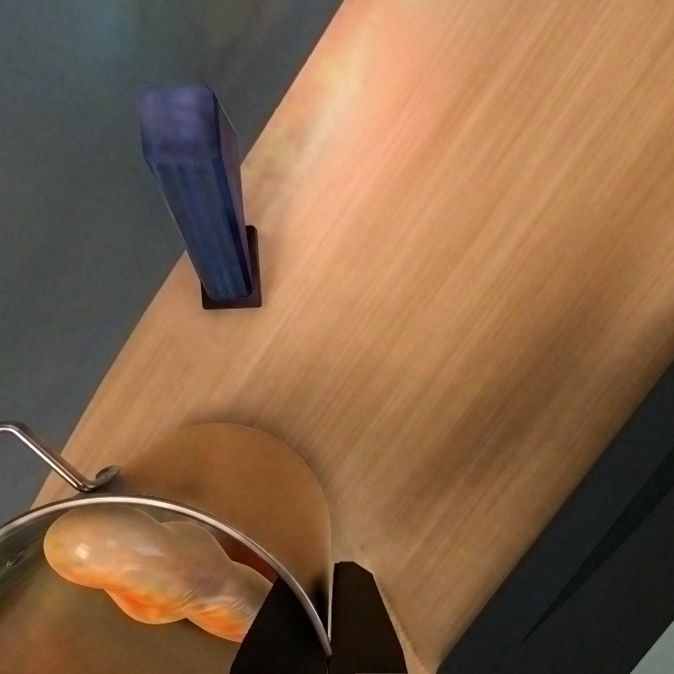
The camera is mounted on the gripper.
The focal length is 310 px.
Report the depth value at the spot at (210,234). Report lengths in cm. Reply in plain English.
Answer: The spot at (210,234) appears at a camera distance of 10.4 centimeters.
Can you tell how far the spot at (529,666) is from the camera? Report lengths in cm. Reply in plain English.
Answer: The depth of the spot at (529,666) is 11.0 centimeters.
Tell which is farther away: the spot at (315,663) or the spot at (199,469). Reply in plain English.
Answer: Between the spot at (315,663) and the spot at (199,469), the object deeper in the scene is the spot at (199,469).
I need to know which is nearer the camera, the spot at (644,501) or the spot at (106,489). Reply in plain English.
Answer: Of the spot at (644,501) and the spot at (106,489), nearest the camera position is the spot at (106,489).
